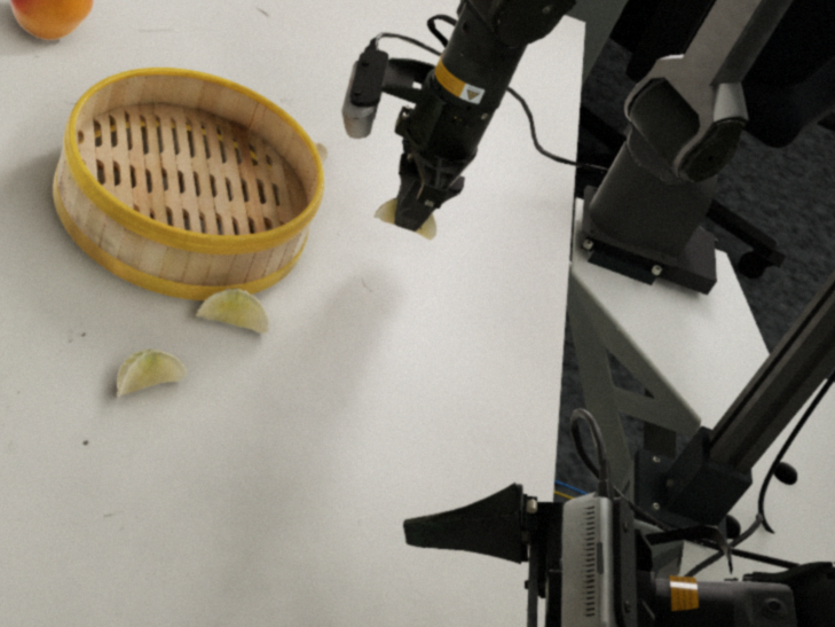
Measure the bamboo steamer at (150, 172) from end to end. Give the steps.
Actual size ≈ 20.6 cm
Opposite edges: (63, 143), (310, 225)
Size in pixels = √((310 - 63)² + (225 - 143)²) = 260 px
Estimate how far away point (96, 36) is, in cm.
127.5
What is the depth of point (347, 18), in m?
1.43
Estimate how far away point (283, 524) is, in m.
0.92
